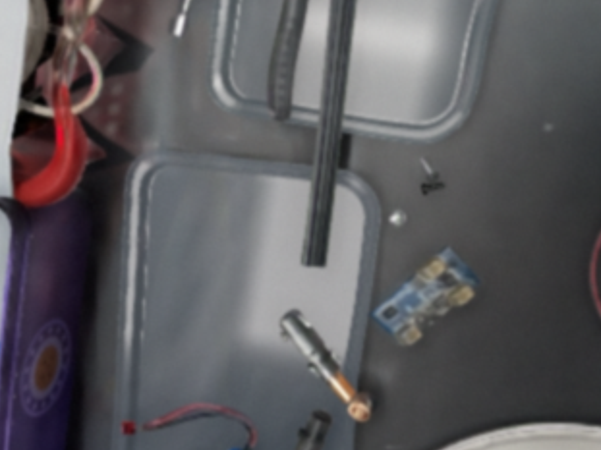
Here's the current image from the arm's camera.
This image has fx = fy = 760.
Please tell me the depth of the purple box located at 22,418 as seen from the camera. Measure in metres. 0.286 metres
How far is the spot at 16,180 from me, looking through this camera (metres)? 0.268 metres
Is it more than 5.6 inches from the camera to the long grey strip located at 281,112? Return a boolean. True
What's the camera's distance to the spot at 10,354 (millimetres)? 270 millimetres
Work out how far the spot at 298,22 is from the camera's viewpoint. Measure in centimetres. 27.4 centimetres
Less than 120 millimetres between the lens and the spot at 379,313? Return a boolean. False
